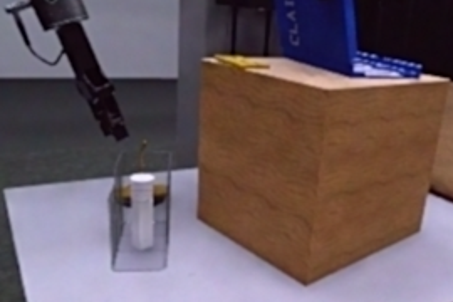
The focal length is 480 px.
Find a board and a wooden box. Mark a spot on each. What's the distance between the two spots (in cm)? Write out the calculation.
Board: pixel (448, 173), depth ≈ 83.8 cm
Wooden box: pixel (286, 130), depth ≈ 50.8 cm
Gap in the image plane ≈ 28.5 cm
Depth gap = 83.8 − 50.8 = 33.0 cm
Distance = √(gap in the image plane² + depth gap²) = √(28.5² + 33.0²) = 43.6 cm
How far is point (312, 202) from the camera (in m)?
0.50
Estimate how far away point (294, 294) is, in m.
0.51
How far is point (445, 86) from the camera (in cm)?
61.7
